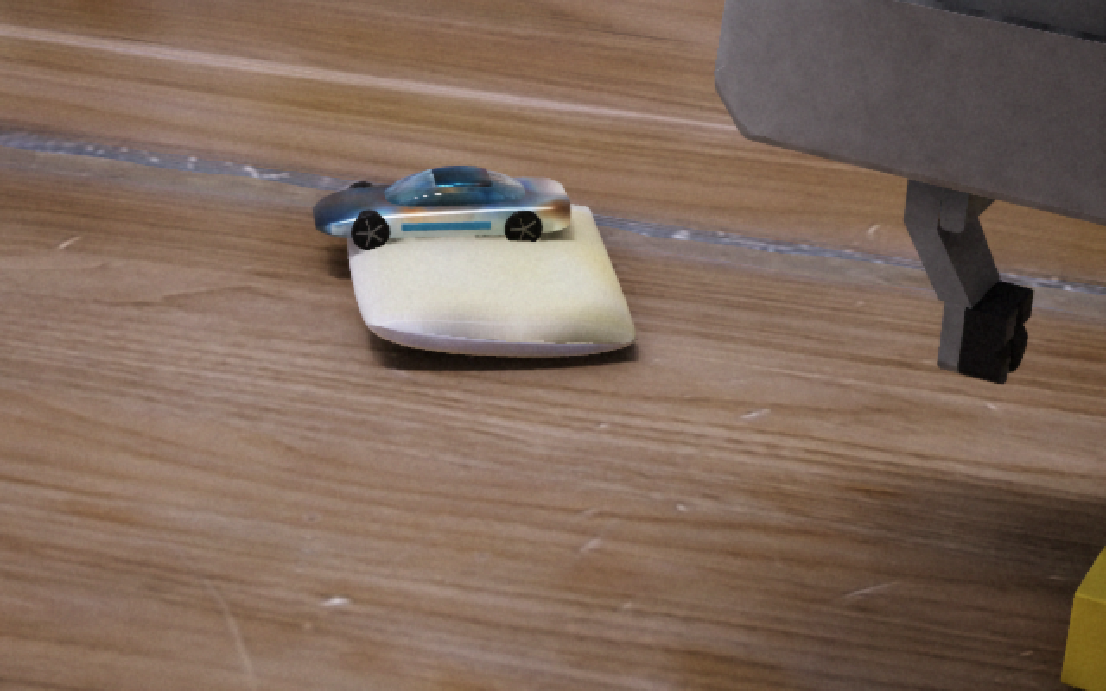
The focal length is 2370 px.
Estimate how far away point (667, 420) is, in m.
0.64
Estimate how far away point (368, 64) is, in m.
0.87
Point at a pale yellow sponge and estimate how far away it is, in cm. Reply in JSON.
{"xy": [439, 311], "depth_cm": 65.6}
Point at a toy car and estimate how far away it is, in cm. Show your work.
Location: (496, 202)
Edges: (312, 213), (568, 199)
Size in the image = sqrt((568 - 312)**2 + (213 - 199)**2) = 256 px
True size ~ 7.7 cm
Depth = focal length * true size / size in the image = 2370 * 7.7 / 256 = 71.3 cm
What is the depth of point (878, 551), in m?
0.58
